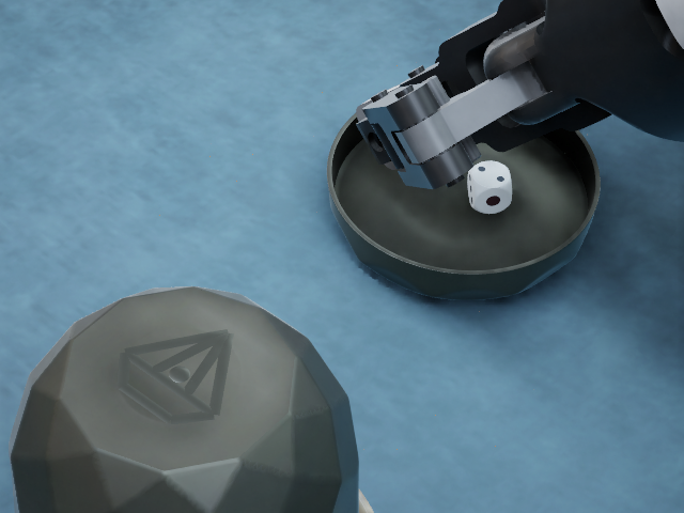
Query: Judge whether the surface at x=600, y=483 lies more than 70 centimetres away from the camera.
Result: No
Query: How far does the camera sit from the white die at pixel x=484, y=183? Round it. Spell it out.
Result: Sixty-one centimetres
Query: Estimate the true distance between the white die at pixel x=484, y=183 and the surface at x=0, y=235. Round it. Spell it out.
Result: Fifteen centimetres
